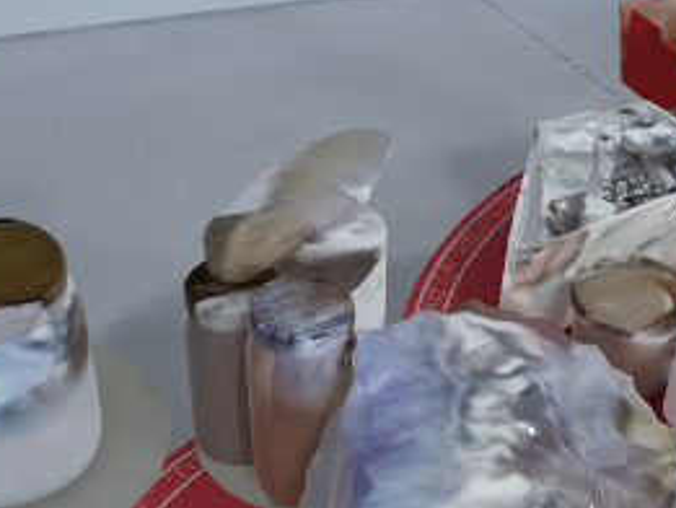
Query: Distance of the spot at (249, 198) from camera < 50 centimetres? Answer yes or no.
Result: No
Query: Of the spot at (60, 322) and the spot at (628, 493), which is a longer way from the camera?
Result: The spot at (60, 322), it's more distant.
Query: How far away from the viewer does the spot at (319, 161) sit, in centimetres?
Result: I'd say 108.7 centimetres.
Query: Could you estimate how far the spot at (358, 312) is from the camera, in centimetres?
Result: Somewhere near 101.7 centimetres.
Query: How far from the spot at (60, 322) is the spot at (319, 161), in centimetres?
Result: Close to 26.5 centimetres.
